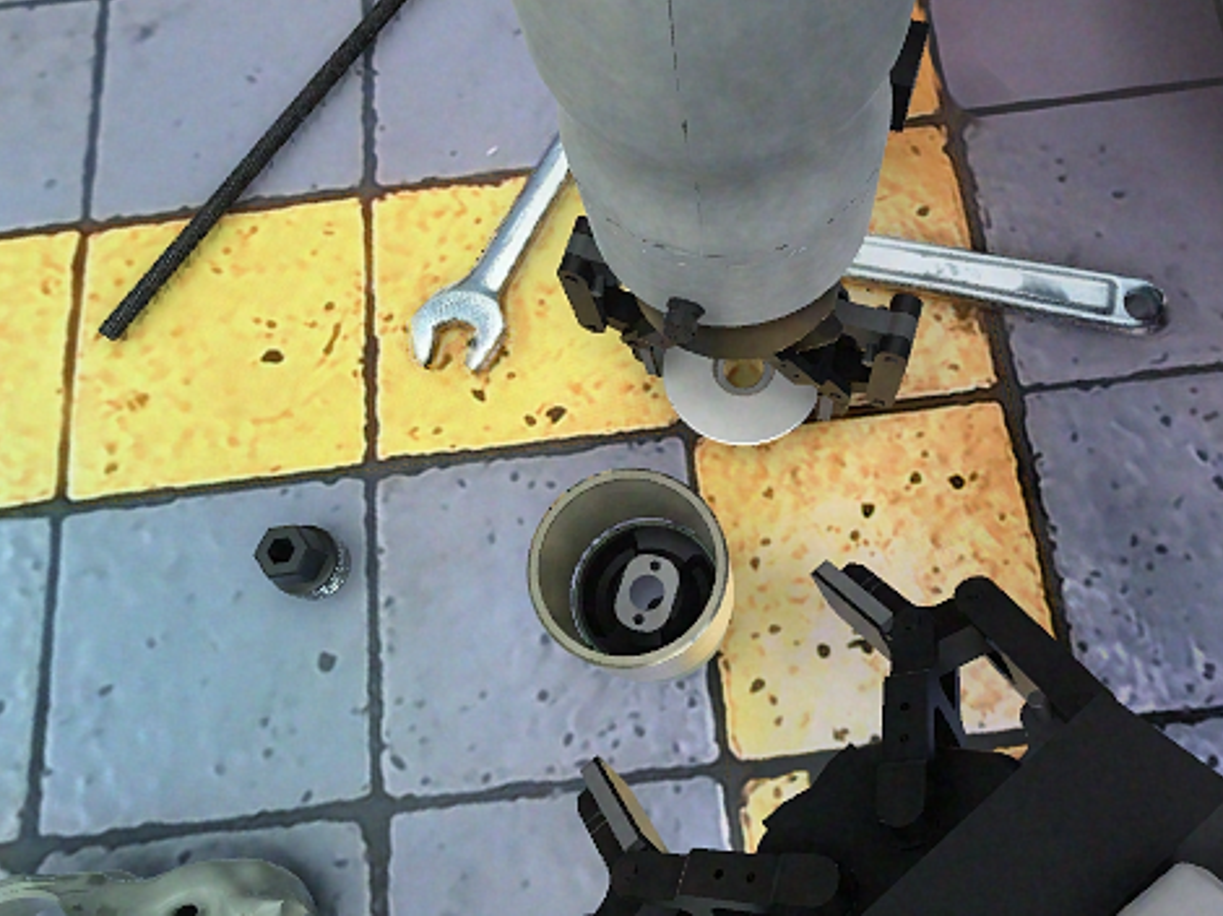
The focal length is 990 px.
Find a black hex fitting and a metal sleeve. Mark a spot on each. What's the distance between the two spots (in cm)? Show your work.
Black hex fitting: pixel (303, 555), depth ~ 42.7 cm
Metal sleeve: pixel (610, 490), depth ~ 35.6 cm
Difference across the image ~ 14.3 cm
Depth difference = 42.7 - 35.6 = 7.1 cm
Distance = sqrt(difference across the image**2 + depth difference**2) = sqrt(14.3**2 + 7.1**2) = 16.0 cm
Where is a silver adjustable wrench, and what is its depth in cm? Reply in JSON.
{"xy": [984, 277], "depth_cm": 48.0}
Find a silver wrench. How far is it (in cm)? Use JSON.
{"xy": [493, 269], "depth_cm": 49.6}
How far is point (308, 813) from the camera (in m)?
0.43
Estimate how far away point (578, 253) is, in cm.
37.3
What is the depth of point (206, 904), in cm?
38.3
